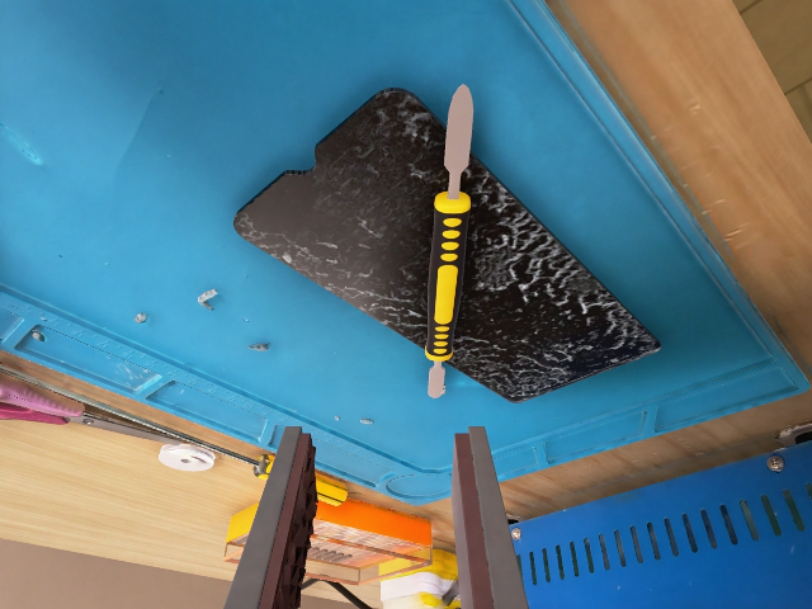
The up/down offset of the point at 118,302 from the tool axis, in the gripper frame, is 1 centimetre down.
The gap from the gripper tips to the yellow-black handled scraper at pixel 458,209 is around 7 centimetres.
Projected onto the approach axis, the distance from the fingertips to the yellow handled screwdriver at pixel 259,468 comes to 14 centimetres.
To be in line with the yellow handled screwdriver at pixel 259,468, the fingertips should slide 8 centimetres left.
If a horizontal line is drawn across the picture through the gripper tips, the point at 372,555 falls below it.
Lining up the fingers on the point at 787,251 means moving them 13 centimetres right and 1 centimetre up.
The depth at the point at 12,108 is 15 centimetres.
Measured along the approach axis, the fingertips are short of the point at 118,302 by 9 centimetres.
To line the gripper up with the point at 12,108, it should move 10 centimetres left and 6 centimetres up.
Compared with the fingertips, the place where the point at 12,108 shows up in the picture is higher.
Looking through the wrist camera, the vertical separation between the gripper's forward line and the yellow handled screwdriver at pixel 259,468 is 15 centimetres down.
